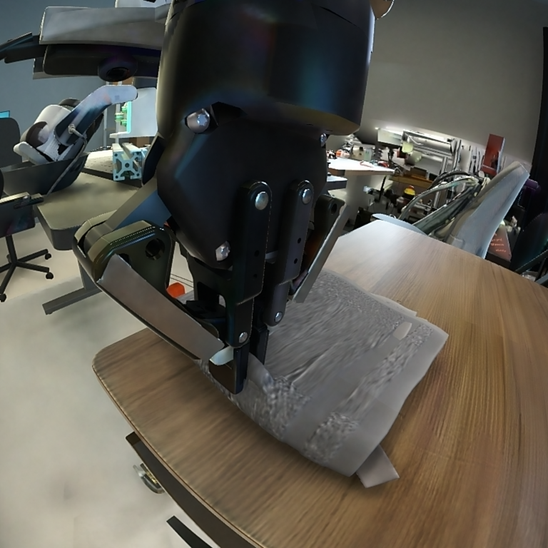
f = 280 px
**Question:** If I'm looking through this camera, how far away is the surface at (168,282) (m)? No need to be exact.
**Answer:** 0.42m

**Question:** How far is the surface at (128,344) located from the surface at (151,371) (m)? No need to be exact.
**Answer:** 0.03m

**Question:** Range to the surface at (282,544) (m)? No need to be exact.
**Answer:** 0.09m

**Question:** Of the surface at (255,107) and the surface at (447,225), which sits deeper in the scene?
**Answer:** the surface at (447,225)

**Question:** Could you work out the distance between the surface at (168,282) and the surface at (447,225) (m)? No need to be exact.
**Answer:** 0.89m

